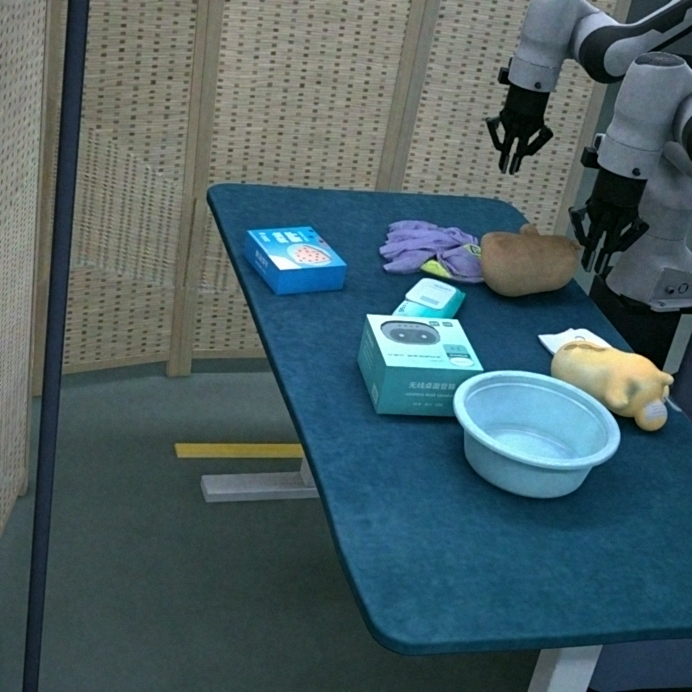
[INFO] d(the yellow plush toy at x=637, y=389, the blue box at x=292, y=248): 2 feet.
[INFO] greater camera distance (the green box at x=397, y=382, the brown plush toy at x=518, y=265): The brown plush toy.
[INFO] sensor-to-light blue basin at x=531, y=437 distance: 7 feet.
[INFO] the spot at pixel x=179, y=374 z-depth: 11 feet.
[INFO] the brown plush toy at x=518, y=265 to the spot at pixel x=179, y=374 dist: 4 feet.
